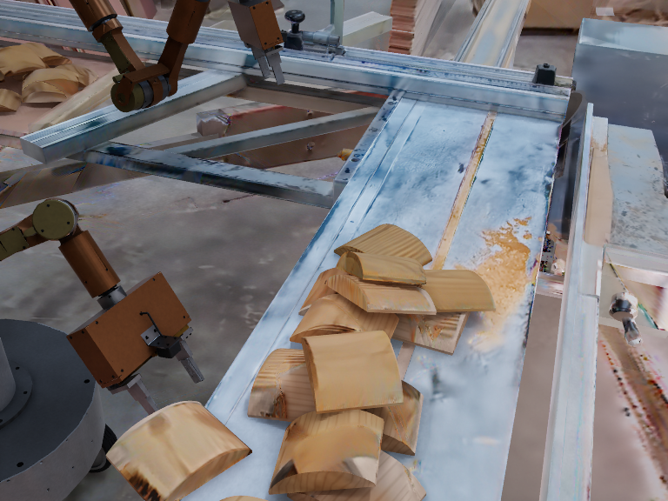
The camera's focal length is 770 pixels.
Operator: Which object lies further away from the lens, the wooden block at <21, 64> or the spot at pixel <265, 115>?
Robot: the spot at pixel <265, 115>
Operator: Quick check: how far is the spot at pixel <385, 424> from the wooden block at <21, 64>? I need it in m.
Robot: about 1.37m
Operator: Please determine how far apart the spot at pixel <484, 417> and the spot at pixel <188, 9> are. I need it in m.
Robot: about 0.95m
Operator: What's the distance to the spot at pixel <188, 9> from the camera position? I need it in m.
Robot: about 1.47m
Operator: Out of the spot at pixel <54, 163> and the spot at pixel <427, 350>, which one is the farther away?
Robot: the spot at pixel <54, 163>
Operator: Please estimate how far the spot at pixel <265, 115> lies from the spot at pixel <259, 414>. I need it in m.
Robot: about 1.78m
Operator: Say the depth of the spot at pixel <484, 417>. I need it in m.
Robot: about 0.97m
